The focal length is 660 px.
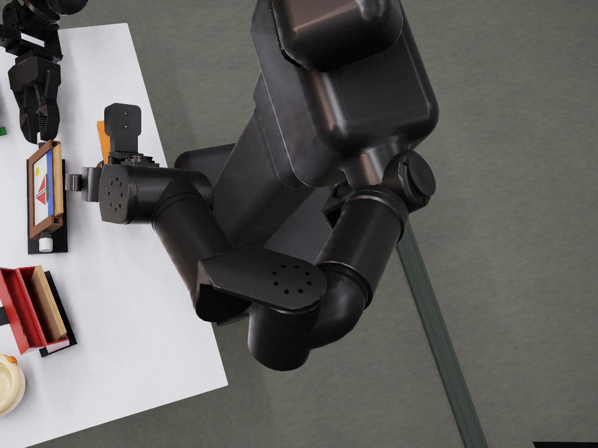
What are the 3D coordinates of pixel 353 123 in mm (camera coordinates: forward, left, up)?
(909, -76, 139)

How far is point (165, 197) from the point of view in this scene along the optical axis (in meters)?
0.84

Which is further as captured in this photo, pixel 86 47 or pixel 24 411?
pixel 86 47

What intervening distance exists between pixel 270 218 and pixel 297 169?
48.1 centimetres

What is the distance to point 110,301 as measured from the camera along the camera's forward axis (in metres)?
1.26

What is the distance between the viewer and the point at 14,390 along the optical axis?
1081 millimetres

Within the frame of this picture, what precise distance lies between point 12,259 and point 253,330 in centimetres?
69.1

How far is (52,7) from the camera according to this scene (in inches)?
47.92

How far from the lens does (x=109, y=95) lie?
1.38 meters

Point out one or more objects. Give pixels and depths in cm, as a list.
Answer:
- box (13,291): 111.6 cm
- tan flat panel (56,334): 115.0 cm

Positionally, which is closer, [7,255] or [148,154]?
[7,255]

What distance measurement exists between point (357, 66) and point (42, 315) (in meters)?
0.73

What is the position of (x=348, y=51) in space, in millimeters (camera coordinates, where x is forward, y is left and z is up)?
(841, -64, 221)

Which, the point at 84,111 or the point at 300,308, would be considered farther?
the point at 84,111

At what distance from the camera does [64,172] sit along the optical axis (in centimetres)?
130.1

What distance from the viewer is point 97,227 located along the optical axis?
1.30 meters

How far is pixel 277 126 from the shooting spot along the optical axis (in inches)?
46.09

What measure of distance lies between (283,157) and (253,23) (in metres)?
0.23
